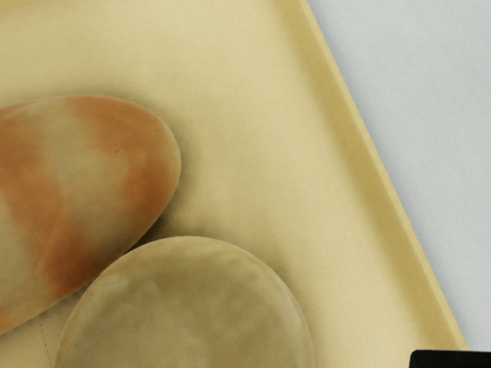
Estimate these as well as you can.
gap between jaw tips and the surface at (376, 347)? 0.081 metres
